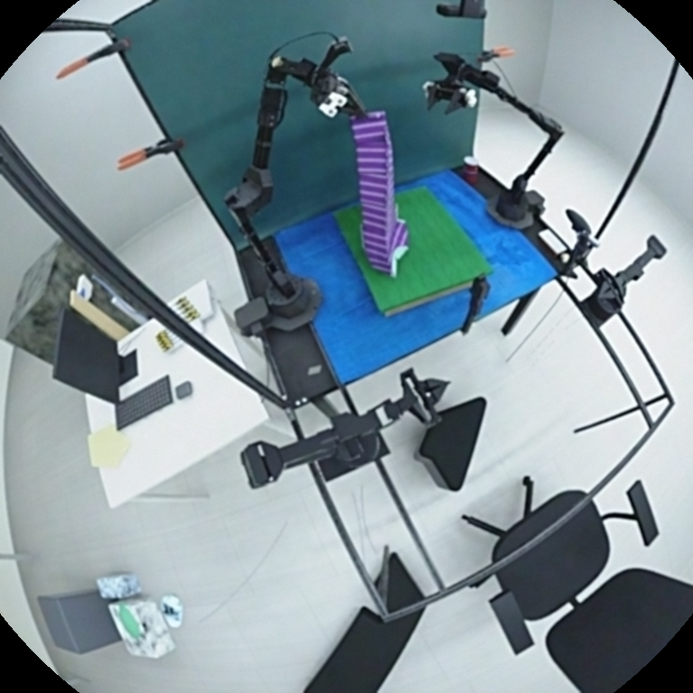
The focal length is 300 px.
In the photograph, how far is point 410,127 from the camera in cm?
96.3

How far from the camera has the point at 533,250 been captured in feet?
3.082

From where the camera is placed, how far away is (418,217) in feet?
3.237

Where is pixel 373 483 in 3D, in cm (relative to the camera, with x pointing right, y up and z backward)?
(13.3, -68.3, -139.9)

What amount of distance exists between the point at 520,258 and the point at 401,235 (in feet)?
1.508

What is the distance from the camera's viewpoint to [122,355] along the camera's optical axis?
105.5 cm

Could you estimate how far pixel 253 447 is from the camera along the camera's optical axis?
51.7 centimetres

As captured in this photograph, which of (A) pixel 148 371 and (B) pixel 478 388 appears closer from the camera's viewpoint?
(A) pixel 148 371

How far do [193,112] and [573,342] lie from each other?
2175 mm

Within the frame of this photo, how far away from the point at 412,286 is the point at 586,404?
4.567ft

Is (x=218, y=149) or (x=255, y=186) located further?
(x=218, y=149)

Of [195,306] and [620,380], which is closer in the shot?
[195,306]

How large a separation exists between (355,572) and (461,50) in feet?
7.651

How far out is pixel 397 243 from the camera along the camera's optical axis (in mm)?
909

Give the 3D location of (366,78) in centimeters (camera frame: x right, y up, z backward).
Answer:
(6.9, 90.3, -73.4)

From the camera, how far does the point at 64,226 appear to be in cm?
17.9

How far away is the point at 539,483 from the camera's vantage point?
1241 millimetres
